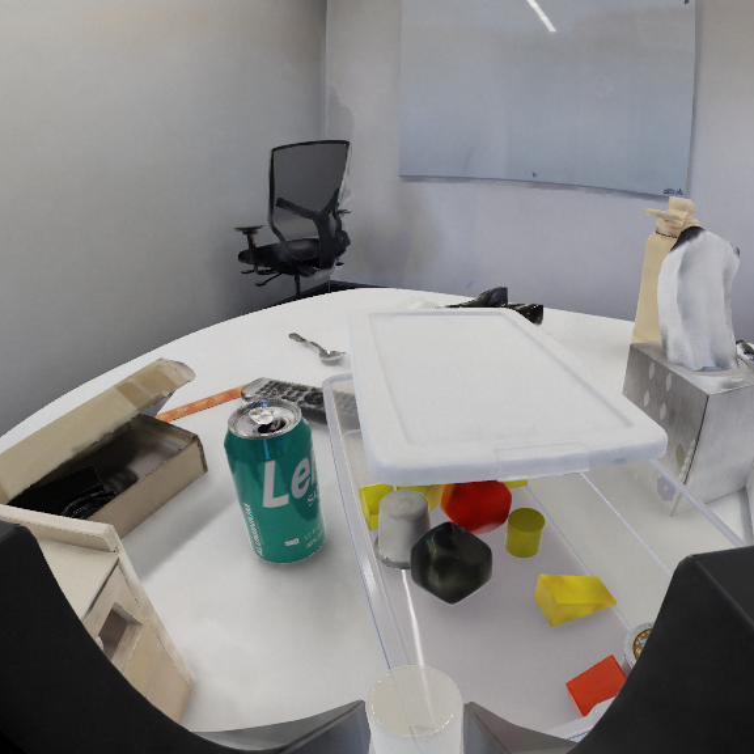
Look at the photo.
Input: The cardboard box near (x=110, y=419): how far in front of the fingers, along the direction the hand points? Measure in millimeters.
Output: 246 mm
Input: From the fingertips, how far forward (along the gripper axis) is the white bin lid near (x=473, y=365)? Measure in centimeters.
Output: 33.0 cm
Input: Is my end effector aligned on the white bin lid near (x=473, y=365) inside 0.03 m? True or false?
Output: false
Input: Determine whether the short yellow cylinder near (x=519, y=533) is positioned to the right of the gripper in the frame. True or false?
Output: true
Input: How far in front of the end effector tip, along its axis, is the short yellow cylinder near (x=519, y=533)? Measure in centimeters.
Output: 24.3 cm
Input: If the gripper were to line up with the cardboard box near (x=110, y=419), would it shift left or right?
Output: left
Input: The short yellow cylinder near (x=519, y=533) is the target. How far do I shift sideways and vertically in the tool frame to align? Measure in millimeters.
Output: 68 mm right, 87 mm down
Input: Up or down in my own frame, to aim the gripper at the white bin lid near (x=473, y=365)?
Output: up
